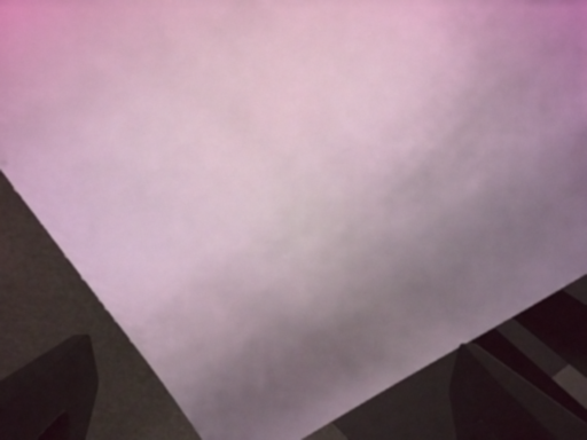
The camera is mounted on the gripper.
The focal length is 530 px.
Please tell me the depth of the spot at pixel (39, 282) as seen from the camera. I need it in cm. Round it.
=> about 94 centimeters
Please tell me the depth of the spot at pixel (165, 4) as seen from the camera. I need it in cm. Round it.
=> about 26 centimeters
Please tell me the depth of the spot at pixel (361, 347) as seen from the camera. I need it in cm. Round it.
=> about 36 centimeters
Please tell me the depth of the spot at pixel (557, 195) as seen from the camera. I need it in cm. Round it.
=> about 36 centimeters
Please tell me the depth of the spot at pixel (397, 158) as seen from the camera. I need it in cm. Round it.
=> about 32 centimeters
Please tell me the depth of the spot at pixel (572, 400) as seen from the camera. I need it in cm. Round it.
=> about 56 centimeters
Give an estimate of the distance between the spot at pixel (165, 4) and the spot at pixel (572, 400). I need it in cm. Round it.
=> about 55 centimeters
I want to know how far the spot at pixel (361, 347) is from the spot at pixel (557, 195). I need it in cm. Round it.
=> about 17 centimeters
